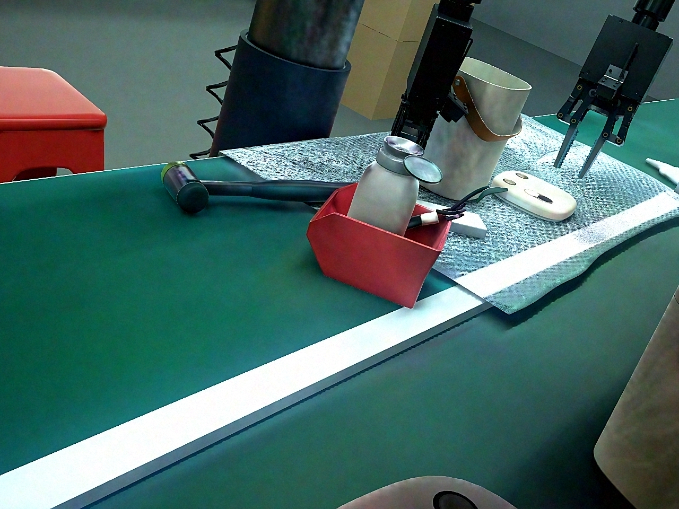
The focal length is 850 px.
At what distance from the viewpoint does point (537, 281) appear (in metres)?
0.937

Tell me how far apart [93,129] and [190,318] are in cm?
113.0

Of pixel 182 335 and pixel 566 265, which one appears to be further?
pixel 566 265

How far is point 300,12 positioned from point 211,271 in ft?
1.474

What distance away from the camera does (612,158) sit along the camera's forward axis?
150.1 centimetres

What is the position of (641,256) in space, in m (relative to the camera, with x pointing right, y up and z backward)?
(0.414, -0.003, -1.162)

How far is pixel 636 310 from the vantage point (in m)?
0.993

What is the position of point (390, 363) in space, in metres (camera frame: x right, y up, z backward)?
(0.044, -0.094, -0.729)

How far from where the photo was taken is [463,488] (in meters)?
0.338

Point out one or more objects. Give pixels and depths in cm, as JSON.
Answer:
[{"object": "red plastic tray", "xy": [336, 239], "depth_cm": 78.7}, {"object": "mallet", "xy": [173, 175], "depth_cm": 84.0}, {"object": "off-white bottle", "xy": [391, 158], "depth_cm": 76.5}]

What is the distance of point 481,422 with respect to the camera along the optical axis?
2.274 ft

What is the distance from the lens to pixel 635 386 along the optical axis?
0.652 metres

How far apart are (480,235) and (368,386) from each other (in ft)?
1.156

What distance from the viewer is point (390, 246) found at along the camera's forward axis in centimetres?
77.6

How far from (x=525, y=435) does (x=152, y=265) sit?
1.133 ft

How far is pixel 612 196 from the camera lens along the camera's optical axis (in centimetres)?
130.1

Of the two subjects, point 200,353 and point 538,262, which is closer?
point 200,353
